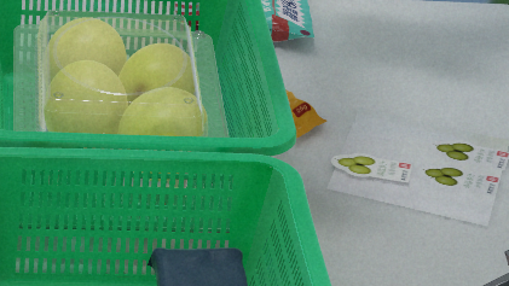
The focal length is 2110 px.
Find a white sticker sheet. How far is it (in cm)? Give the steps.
Location: (461, 191)
Endpoints: (343, 146), (499, 183)
Apparent size = √((499 − 343)² + (183 − 146)²) = 160 px
Actual size ≈ 14.2 cm
Distance from the camera = focal length × actual size ÷ apparent size = 2110 × 14.2 ÷ 160 = 187.3 cm
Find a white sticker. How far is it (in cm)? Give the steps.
Location: (398, 171)
Endpoints: (331, 159), (410, 173)
Apparent size = √((410 − 331)² + (173 − 159)²) = 80 px
Actual size ≈ 7.1 cm
Distance from the camera = focal length × actual size ÷ apparent size = 2110 × 7.1 ÷ 80 = 187.3 cm
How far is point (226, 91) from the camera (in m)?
1.934
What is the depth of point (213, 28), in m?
1.983
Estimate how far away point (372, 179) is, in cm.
186.4
